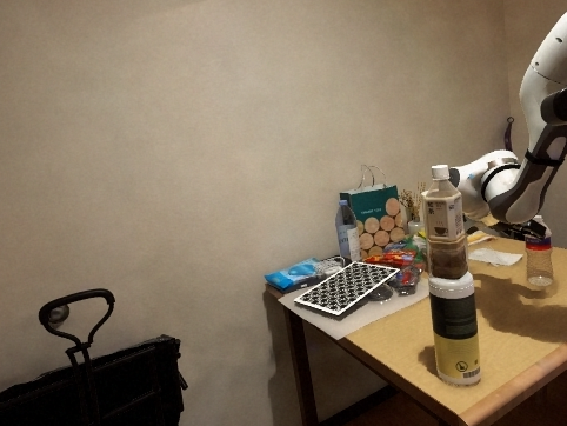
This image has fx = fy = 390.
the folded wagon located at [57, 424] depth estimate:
3.5 feet
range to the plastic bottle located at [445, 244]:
2.4 feet
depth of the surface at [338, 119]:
5.2 feet
